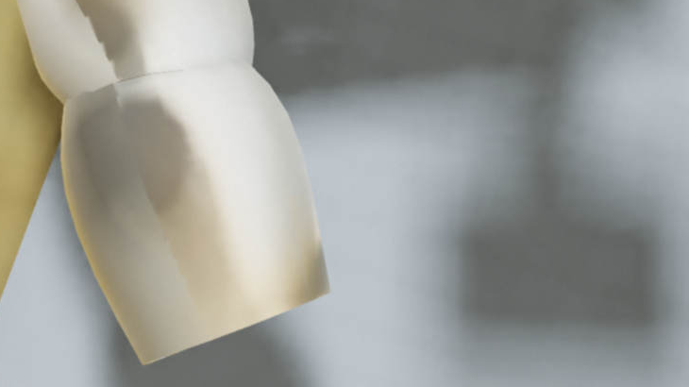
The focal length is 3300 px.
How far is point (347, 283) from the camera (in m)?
0.64
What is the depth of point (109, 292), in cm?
52.3
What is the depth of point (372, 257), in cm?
64.4
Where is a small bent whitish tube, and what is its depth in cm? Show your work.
Pixel: (92, 0)
Edges: (63, 115), (252, 59)
Span in the image = √((252 - 63)² + (115 - 59)²) = 197 px
Real span ≈ 3.1 cm
Distance from the camera = focal length · real span / span in the image = 3300 · 3.1 / 197 = 51.9 cm
